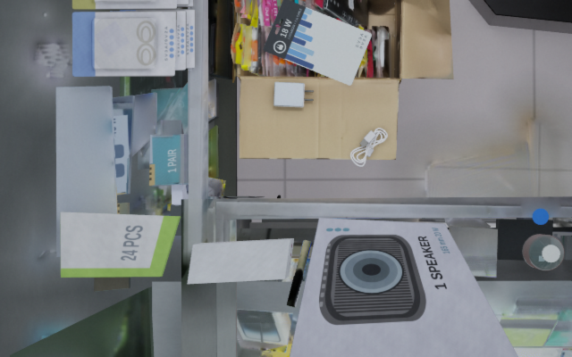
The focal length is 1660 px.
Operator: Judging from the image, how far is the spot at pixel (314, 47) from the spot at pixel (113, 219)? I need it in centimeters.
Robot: About 52 cm.
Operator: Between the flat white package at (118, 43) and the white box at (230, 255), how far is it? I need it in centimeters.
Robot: It's about 45 cm.
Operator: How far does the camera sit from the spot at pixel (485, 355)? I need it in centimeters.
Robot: 301 cm from the camera.
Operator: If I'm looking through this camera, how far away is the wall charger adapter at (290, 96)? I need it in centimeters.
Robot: It's roughly 317 cm from the lens.
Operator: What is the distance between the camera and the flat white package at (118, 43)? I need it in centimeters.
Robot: About 304 cm.
